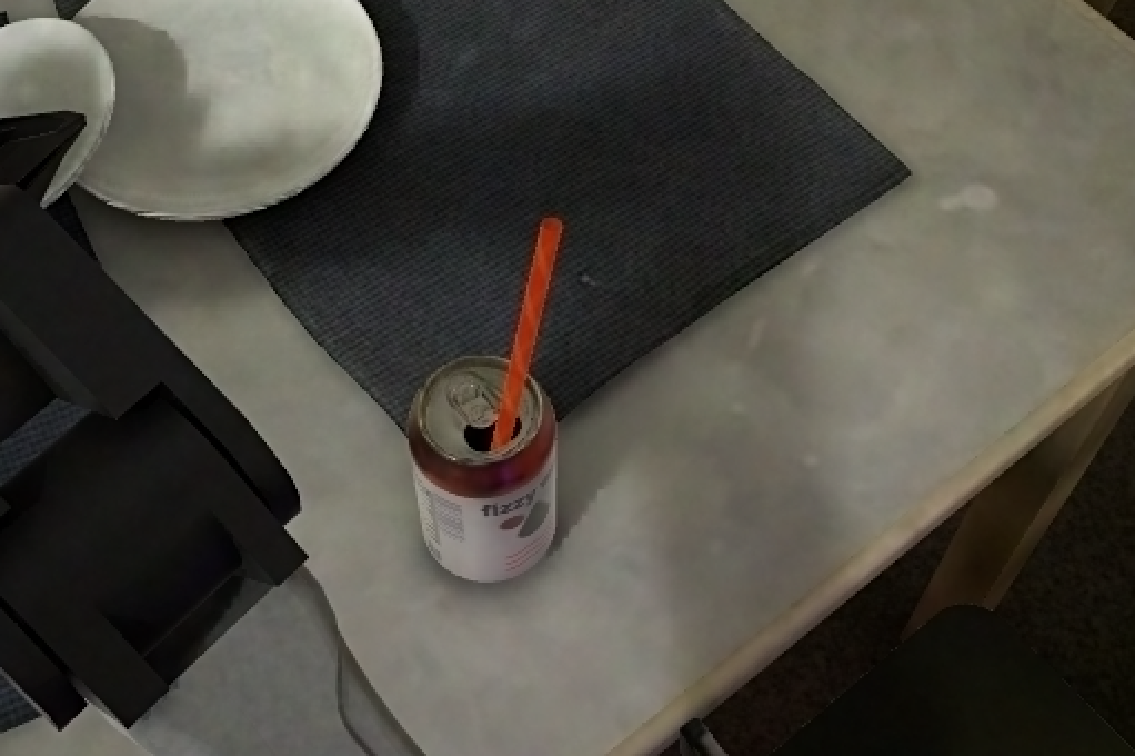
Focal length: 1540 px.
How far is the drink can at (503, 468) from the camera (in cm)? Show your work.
Actual span ≈ 6.3 cm
Endpoints: (413, 468), (555, 468)
Apparent span = 555 − 413 = 142 px
Distance from the camera = focal length × actual span ÷ apparent span = 1540 × 6.3 ÷ 142 = 68.3 cm
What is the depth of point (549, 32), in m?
0.938
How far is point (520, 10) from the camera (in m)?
0.947
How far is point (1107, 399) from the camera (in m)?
1.047
